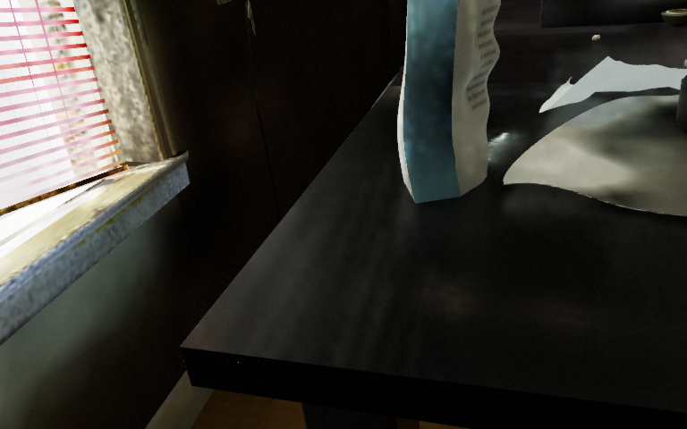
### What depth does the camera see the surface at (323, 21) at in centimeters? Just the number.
199

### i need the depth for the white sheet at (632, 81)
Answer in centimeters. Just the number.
48

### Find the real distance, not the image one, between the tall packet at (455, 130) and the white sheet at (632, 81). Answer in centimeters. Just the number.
22

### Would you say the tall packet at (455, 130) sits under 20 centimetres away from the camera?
No.

